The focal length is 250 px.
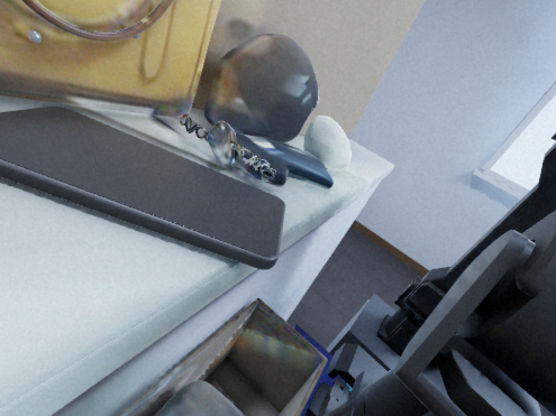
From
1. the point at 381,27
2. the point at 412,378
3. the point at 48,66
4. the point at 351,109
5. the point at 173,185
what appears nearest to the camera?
the point at 412,378

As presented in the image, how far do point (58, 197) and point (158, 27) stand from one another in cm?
15.2

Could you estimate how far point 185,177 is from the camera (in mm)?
163

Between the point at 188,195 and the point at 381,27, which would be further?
the point at 381,27

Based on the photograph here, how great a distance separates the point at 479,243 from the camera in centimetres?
28.1

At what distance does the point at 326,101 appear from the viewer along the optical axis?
455 mm

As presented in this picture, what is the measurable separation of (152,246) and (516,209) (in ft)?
1.114

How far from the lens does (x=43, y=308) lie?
8.3 centimetres

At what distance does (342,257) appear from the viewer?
78.16 inches

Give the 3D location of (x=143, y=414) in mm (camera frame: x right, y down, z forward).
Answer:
(-83, 130, 161)

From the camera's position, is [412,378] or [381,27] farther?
[381,27]

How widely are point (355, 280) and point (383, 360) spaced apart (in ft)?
4.963

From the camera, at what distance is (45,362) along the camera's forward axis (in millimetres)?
73

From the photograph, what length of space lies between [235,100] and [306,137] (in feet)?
0.381

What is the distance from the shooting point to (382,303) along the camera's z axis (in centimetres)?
48.2

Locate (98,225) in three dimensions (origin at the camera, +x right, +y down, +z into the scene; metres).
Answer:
(-0.078, 0.008, 0.118)

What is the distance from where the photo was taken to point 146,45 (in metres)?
0.203
